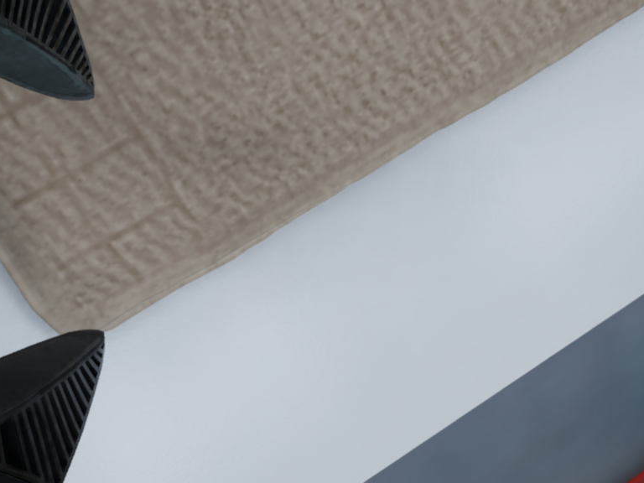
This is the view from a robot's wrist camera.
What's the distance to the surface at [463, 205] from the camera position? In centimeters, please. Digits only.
31.7

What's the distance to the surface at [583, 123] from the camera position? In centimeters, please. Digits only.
32.2

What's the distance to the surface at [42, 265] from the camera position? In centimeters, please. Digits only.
25.5

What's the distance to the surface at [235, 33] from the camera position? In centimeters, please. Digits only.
24.7

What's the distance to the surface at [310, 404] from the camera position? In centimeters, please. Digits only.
33.2

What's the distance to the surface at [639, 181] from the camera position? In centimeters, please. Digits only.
34.9

